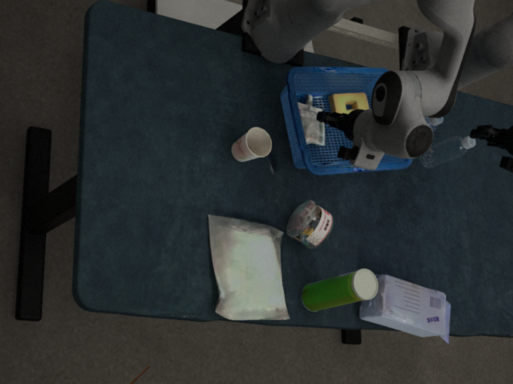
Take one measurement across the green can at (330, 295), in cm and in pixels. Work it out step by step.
Actual size: about 6.6 cm
Edge pixels: (326, 279), (333, 307)
Size in pixels = sqrt((333 - 326)^2 + (307 - 279)^2) = 29 px
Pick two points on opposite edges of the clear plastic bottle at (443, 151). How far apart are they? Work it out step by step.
Actual size: about 5.4 cm
Edge pixels: (439, 142), (447, 161)
Size in pixels = sqrt((447 - 439)^2 + (161 - 142)^2) = 21 px
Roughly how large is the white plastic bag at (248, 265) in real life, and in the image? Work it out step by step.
Actual size: about 23.3 cm
Edge pixels: (245, 220), (252, 319)
Size in pixels = sqrt((252 - 245)^2 + (319 - 220)^2) = 99 px
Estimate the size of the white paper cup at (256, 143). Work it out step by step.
Actual size: about 9.5 cm
Edge pixels: (237, 160), (267, 134)
Size in pixels = sqrt((267 - 237)^2 + (160 - 134)^2) = 40 px
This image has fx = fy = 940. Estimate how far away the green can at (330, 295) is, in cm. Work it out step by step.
Depth = focal length * actual size / size in pixels = 940 * 6.6 / 29 = 213.9 cm
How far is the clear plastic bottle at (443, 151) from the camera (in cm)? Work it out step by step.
Depth = focal length * actual size / size in pixels = 940 * 5.4 / 21 = 241.7 cm
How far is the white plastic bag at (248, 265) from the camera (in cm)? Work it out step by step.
Depth = focal length * actual size / size in pixels = 940 * 23.3 / 99 = 221.2 cm
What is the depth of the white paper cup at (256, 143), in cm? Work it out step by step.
Depth = focal length * actual size / size in pixels = 940 * 9.5 / 40 = 223.2 cm
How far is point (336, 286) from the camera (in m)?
2.091
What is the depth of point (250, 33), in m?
2.280
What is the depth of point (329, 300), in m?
2.120
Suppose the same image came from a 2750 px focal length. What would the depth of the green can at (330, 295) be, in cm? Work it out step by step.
Depth = focal length * actual size / size in pixels = 2750 * 6.6 / 29 = 625.9 cm
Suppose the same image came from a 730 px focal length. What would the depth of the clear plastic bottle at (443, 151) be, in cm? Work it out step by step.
Depth = focal length * actual size / size in pixels = 730 * 5.4 / 21 = 187.7 cm
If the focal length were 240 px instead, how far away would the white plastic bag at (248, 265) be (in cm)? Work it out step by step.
Depth = focal length * actual size / size in pixels = 240 * 23.3 / 99 = 56.5 cm
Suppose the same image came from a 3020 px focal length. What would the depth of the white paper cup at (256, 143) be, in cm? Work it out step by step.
Depth = focal length * actual size / size in pixels = 3020 * 9.5 / 40 = 717.2 cm
